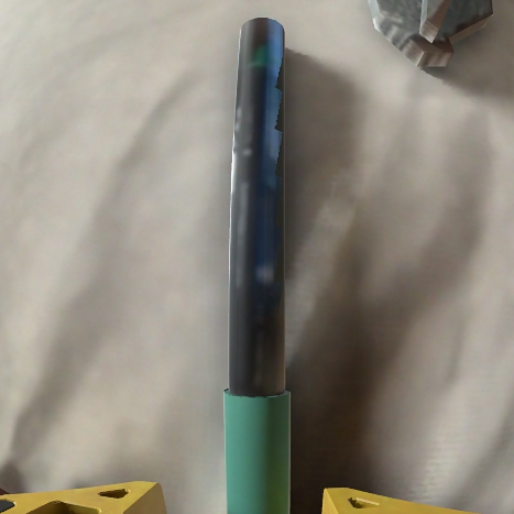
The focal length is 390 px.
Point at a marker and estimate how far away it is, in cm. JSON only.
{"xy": [264, 52], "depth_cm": 9.0}
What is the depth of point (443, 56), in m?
0.099
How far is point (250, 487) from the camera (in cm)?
7.8
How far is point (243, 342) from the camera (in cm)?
8.3
